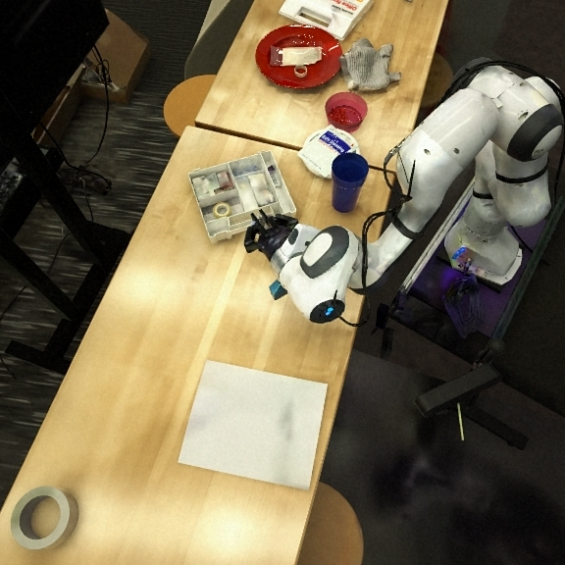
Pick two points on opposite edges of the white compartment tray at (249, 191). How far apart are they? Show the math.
Actual span ~ 22.9 cm
Opposite edges: (199, 208), (283, 180)
Span in pixels = sqrt((283 - 199)**2 + (208 - 180)**2) = 89 px
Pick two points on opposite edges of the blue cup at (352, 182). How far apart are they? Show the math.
Actual span ~ 7.5 cm
Opposite edges: (332, 182), (364, 182)
Span in pixels = 364 - 332 = 32 px
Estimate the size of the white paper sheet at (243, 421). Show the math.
Actual span ~ 28.0 cm
Opposite edges: (191, 411), (318, 437)
Span in pixels = sqrt((318 - 191)**2 + (437 - 411)**2) = 130 px
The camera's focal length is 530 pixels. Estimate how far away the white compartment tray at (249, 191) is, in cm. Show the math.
Distance = focal length * actual span / span in pixels = 530 * 22.9 / 89 = 136.4 cm
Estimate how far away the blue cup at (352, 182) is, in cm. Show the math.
Distance = focal length * actual span / span in pixels = 530 * 7.5 / 32 = 124.2 cm
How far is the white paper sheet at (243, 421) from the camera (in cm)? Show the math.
Distance = focal length * actual span / span in pixels = 530 * 28.0 / 130 = 114.2 cm
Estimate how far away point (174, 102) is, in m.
1.938
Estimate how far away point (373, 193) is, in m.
1.386
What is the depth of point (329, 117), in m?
1.428
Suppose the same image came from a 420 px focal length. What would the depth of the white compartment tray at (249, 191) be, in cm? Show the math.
Distance = focal length * actual span / span in pixels = 420 * 22.9 / 89 = 108.1 cm
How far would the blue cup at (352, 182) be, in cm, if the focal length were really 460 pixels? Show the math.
Distance = focal length * actual span / span in pixels = 460 * 7.5 / 32 = 107.8 cm
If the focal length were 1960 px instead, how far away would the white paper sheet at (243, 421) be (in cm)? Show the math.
Distance = focal length * actual span / span in pixels = 1960 * 28.0 / 130 = 422.2 cm
